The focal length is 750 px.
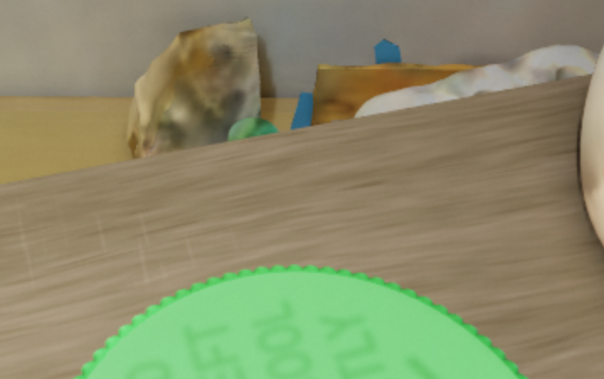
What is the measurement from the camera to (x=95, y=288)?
1.053 ft

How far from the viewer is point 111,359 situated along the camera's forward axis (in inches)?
3.14

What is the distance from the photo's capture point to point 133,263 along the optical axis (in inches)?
12.99

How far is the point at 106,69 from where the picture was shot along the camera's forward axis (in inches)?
44.80

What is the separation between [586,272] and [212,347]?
302mm

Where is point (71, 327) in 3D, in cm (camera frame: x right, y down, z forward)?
(-9.9, 5.9, 31.0)

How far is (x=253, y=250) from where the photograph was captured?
0.340 meters

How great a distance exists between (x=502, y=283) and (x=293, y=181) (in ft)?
0.347

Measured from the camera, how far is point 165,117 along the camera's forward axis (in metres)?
1.008

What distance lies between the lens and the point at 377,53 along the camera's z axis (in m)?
0.982

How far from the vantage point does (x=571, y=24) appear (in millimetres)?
1138

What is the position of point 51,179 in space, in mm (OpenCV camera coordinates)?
(-121, -5, 352)

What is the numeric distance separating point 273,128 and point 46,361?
648 millimetres

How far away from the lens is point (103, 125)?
45.00 inches

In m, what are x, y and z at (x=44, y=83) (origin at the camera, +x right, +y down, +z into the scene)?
(-0.402, -0.165, 1.151)

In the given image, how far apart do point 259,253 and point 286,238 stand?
0.049 ft
